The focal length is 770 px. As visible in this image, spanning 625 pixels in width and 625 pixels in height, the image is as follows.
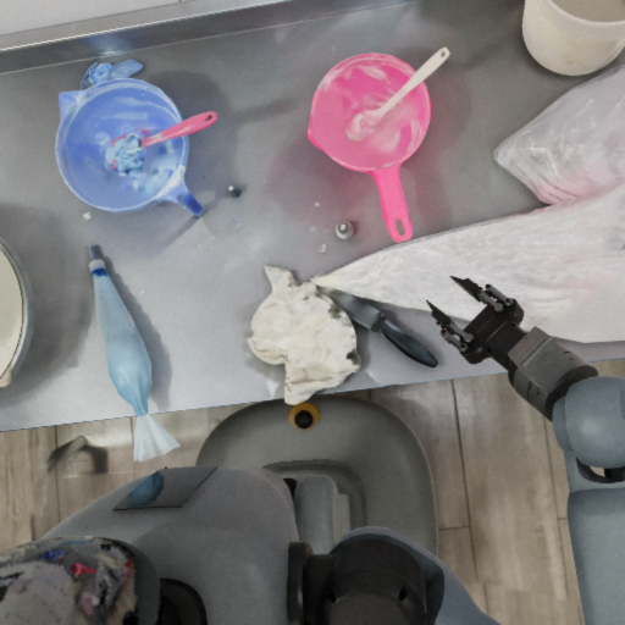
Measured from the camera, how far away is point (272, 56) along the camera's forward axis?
119.6 centimetres

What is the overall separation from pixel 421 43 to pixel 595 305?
467 mm

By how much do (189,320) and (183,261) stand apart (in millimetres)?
91

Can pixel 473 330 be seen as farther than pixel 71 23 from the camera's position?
No

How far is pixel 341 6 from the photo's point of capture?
1165 mm

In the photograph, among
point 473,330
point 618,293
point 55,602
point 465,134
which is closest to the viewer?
point 55,602

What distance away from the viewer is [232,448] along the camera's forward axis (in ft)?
5.72

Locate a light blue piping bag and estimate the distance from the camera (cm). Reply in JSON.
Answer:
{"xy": [134, 375], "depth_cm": 112.3}

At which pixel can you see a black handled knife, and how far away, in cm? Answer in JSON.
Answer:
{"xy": [415, 353], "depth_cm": 110.5}

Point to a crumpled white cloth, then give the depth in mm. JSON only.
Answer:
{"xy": [320, 347], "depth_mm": 1116}

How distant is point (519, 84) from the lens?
1140 mm

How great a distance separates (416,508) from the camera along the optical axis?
168.4 cm

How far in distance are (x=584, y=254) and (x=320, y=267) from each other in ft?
1.24

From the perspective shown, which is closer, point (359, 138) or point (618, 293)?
point (618, 293)

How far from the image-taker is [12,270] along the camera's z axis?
1.10 meters

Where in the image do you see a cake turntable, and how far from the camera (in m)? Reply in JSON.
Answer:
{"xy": [12, 259], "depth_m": 1.103}

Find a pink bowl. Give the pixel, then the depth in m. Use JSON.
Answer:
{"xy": [407, 126], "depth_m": 1.151}

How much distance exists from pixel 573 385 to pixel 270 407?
103.0 cm

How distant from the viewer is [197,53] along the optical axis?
47.77 inches

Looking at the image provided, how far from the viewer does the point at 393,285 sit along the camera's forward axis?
1.12 metres

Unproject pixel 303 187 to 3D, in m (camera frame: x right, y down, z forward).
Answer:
(-0.014, -0.190, 1.172)

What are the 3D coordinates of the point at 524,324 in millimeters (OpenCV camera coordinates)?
(300, 16, 1093)

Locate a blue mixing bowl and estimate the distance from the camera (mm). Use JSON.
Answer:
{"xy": [82, 159], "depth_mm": 1180}
